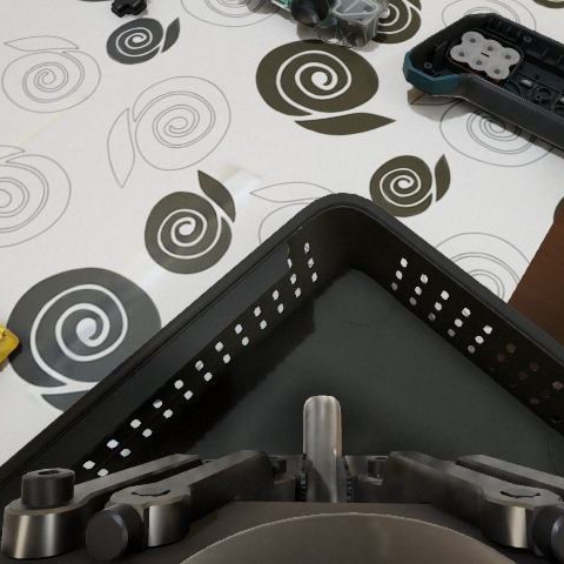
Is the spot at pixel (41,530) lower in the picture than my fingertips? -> yes
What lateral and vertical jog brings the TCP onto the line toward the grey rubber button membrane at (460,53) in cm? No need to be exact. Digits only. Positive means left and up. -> (-9, 23)
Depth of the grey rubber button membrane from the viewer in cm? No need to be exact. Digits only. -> 34
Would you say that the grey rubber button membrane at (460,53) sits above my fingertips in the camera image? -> yes
